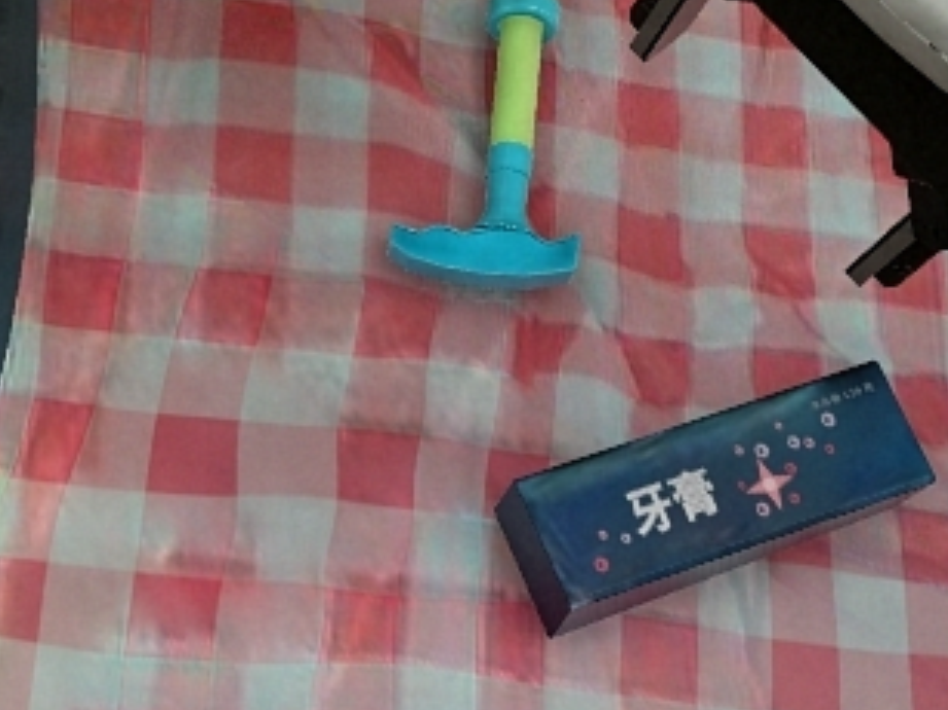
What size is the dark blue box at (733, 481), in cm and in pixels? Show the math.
Physical span ≈ 16.5 cm
Opposite edges: (519, 564), (905, 416)
Span in pixels = √((905 − 519)² + (564 − 416)²) = 413 px
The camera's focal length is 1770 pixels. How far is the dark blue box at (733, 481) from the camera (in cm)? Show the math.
Depth = focal length × physical span ÷ span in pixels = 1770 × 16.5 ÷ 413 = 70.7 cm
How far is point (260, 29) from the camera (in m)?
0.725
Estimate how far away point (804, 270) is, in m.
0.746
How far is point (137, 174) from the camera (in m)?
0.689
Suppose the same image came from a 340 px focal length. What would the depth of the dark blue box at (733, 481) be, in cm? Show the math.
Depth = focal length × physical span ÷ span in pixels = 340 × 16.5 ÷ 413 = 13.6 cm
